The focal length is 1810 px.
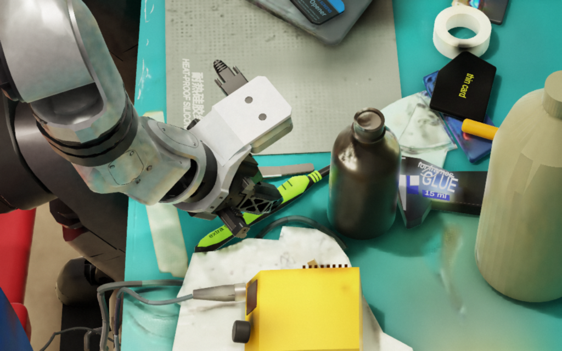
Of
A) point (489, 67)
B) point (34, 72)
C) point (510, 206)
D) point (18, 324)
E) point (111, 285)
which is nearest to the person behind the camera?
point (34, 72)

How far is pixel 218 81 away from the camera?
144.7 centimetres

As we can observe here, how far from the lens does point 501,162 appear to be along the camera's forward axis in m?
1.385

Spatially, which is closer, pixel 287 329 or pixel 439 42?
pixel 287 329

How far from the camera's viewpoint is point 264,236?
1535 mm

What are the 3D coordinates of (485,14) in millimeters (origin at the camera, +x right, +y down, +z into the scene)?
(190, -149, 1675)

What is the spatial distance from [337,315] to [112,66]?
31.3 cm

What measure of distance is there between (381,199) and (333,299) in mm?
101

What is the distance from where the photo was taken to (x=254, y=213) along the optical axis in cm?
150.0

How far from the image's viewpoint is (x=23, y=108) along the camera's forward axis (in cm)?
162.1

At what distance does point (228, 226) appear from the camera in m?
1.448

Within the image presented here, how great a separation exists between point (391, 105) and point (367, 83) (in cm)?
3.4

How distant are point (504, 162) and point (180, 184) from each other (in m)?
0.250

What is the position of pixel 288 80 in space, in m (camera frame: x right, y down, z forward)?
(0.007, -0.086, 1.633)

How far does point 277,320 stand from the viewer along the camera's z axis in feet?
4.692

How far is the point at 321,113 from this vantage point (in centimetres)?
161.1

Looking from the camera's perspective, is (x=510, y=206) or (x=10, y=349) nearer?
(x=510, y=206)

